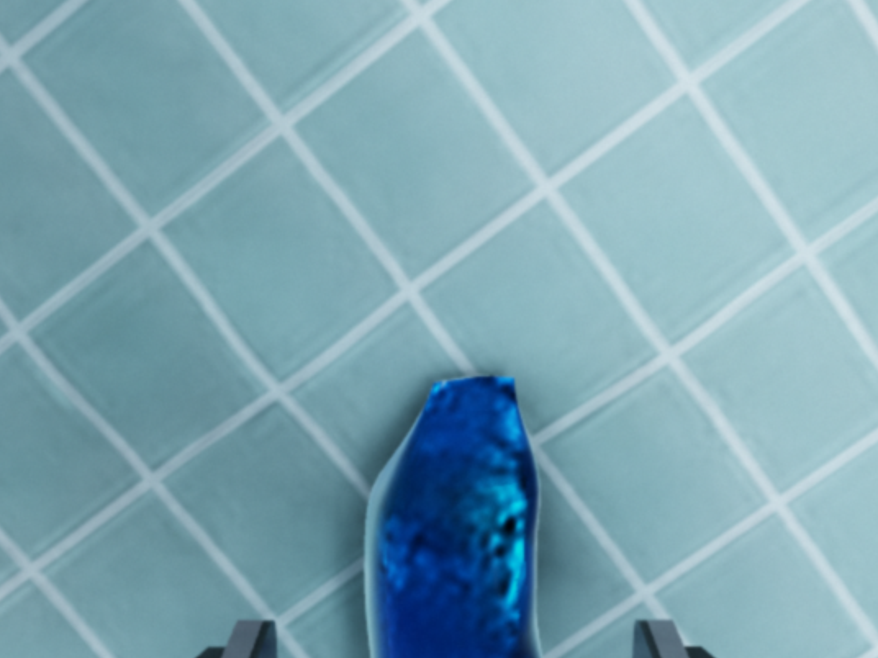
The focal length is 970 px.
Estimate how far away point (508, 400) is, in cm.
21.5
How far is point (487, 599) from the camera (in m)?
0.193
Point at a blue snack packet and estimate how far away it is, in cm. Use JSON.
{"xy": [461, 511], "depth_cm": 19.7}
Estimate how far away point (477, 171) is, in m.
0.216
